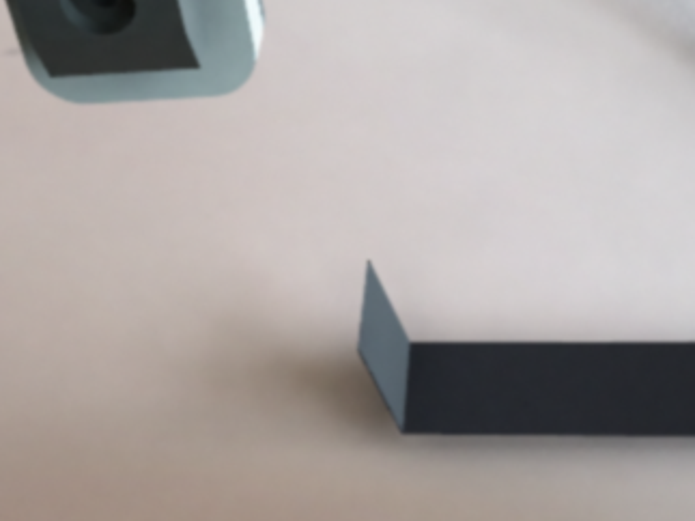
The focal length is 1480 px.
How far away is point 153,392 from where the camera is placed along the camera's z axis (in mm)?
221

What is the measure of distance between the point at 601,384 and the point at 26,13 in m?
0.11

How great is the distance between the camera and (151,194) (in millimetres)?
258

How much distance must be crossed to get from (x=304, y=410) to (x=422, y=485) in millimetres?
23

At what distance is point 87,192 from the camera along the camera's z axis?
26.0cm

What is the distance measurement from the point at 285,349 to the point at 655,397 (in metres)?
0.06

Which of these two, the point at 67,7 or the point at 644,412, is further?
the point at 644,412

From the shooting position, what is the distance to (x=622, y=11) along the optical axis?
0.29m

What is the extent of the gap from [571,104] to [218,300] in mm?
77

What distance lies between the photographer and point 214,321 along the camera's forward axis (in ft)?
0.76

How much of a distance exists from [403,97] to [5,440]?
10.0 cm

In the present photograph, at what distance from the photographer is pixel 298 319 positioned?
0.754 feet

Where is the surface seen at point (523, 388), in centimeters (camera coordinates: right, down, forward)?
(2.5, 1.8, 20.9)

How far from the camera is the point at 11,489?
0.21 m

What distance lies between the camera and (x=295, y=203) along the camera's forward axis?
0.25 metres

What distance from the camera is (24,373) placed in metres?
0.23

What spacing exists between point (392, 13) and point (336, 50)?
0.02 metres

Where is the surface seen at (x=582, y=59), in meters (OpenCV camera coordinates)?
(0.044, -0.038, 0.277)

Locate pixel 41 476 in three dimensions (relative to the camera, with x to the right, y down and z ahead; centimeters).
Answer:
(-4.3, 3.0, 21.0)
